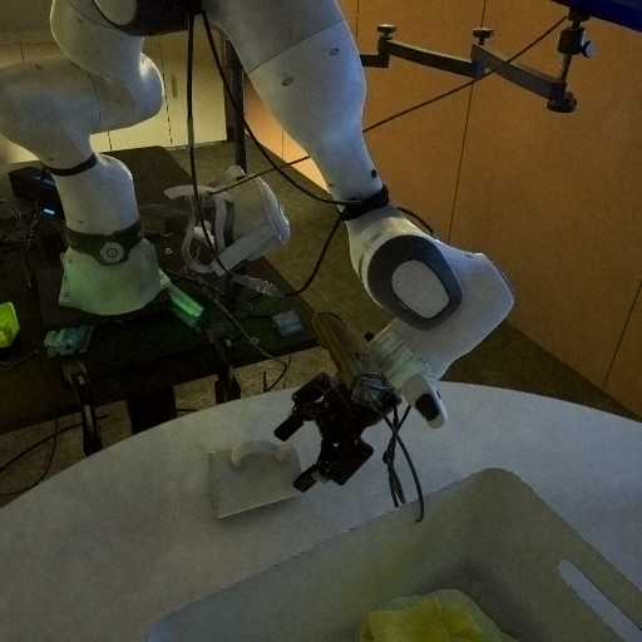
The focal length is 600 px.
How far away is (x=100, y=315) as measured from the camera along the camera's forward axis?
3.257 ft

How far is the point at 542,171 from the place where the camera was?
2106 millimetres

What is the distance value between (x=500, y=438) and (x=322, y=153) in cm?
48.5

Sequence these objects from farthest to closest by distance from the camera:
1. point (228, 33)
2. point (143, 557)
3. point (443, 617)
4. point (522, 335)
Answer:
1. point (522, 335)
2. point (143, 557)
3. point (228, 33)
4. point (443, 617)

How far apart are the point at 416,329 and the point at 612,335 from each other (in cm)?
159.2

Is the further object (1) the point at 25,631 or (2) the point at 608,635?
(1) the point at 25,631

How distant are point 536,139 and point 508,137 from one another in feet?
0.441

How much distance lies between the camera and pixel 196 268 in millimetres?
929

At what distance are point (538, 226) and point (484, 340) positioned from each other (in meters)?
0.475

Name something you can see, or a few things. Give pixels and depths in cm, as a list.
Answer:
- grey stepped block (289, 326): 105.8 cm
- white mug (255, 487): 72.0 cm

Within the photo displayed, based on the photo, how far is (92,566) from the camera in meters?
0.688

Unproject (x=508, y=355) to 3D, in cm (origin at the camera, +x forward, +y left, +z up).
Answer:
(226.6, -70.7, -13.0)

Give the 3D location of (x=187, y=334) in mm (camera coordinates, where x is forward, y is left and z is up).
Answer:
(1023, 227, -22)

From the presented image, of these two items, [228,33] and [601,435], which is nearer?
[228,33]

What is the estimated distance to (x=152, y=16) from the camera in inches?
22.11

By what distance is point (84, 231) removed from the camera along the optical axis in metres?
0.927

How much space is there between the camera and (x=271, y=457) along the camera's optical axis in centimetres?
74.2

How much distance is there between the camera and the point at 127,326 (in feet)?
3.404
